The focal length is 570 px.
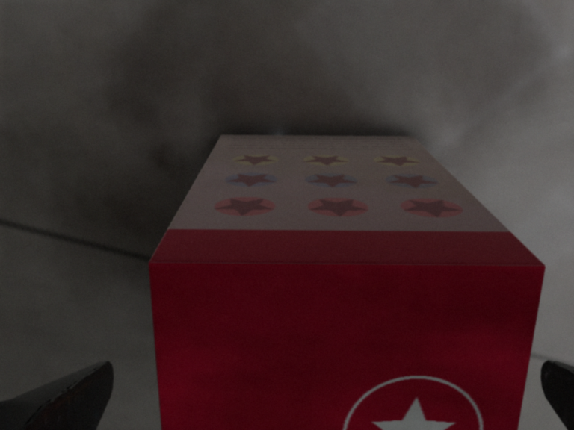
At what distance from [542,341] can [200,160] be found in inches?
5.92

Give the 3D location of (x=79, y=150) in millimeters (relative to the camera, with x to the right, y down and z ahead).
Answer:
(-73, -23, 201)

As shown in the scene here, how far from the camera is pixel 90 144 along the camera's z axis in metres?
0.20

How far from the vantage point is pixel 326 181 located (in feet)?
0.47

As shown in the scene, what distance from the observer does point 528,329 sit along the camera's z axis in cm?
10.0

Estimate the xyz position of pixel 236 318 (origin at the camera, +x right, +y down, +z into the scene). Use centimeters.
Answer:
(-0.9, 1.8, 9.9)

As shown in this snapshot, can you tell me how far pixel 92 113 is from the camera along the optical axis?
197 millimetres

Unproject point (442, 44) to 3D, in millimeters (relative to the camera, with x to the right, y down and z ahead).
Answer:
(51, -56, 189)

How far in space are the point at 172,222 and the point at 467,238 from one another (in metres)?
0.06

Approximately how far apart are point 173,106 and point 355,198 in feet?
0.30

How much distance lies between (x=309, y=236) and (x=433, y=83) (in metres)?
0.11

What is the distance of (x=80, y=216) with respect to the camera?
20.9 cm

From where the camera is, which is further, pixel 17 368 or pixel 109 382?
pixel 17 368

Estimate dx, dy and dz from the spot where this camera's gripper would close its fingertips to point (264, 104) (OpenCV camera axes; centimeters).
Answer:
(-1.7, -7.1, 6.1)

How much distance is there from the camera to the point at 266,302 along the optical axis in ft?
0.32

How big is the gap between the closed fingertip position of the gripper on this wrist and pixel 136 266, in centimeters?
10.5

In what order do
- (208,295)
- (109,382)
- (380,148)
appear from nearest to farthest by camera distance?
(208,295) < (109,382) < (380,148)

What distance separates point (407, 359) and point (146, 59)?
136 millimetres

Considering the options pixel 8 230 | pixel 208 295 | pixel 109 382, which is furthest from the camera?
pixel 8 230

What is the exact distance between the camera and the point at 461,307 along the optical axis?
3.87 inches

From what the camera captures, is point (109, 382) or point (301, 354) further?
point (109, 382)

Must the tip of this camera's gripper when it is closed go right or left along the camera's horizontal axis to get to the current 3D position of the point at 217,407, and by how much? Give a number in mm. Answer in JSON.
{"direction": "left", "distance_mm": 22}

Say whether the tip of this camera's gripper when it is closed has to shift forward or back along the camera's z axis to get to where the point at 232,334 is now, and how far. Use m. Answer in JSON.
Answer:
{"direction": "back", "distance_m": 0.034}

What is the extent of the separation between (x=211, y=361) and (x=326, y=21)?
0.13m

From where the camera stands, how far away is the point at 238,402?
10.5 centimetres

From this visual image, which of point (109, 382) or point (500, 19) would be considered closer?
point (109, 382)

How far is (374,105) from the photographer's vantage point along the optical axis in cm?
19.6
